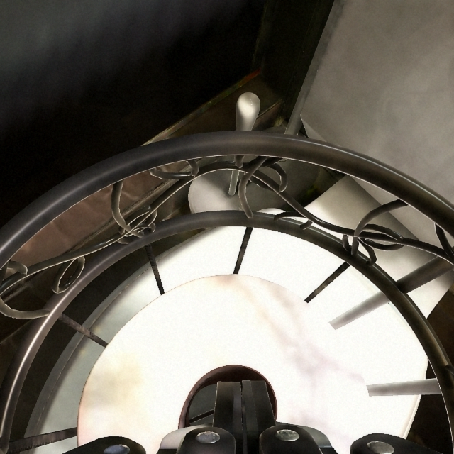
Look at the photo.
Measured sideways from the fingers, the position of pixel <272, 352> is 0.7 in right.
Measured sideways from the fingers, the position of pixel <129, 431> is 1.9 in left.
Measured sideways from the fingers, the position of pixel <357, 428> is 2.2 in right.
In the pointing direction, the distance still to close between the jaws and pixel <129, 431> is 2.3 in.
Moving straight along its axis, the tool tip reaches the level of pixel <357, 428> after 2.5 in.
